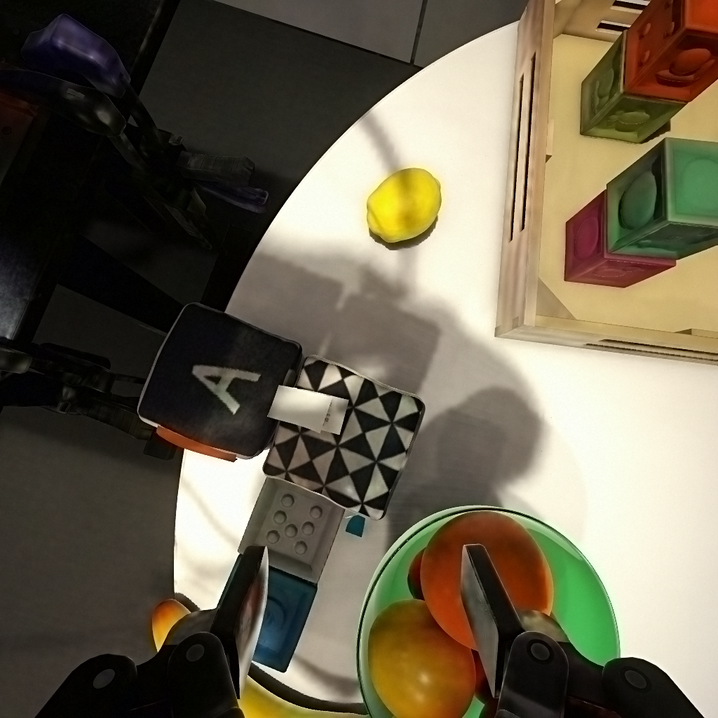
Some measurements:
**How far back from the lens is the magenta cube located at 590,233? A rough figure will do.**
12 inches

**How far is the surface at 525,242 away from the magenta cube located at 590,233? A rough figure will do.**
2 inches

**Tell me the distance from the viewpoint to the green cube located at 641,213. A rough figure will do.**
10 inches

**Guess how far the surface at 226,362 is from the lens. A rough figure will do.**
9 inches

**I'd like the distance from the camera to the surface at 27,551. A rough figure will do.**
38 inches

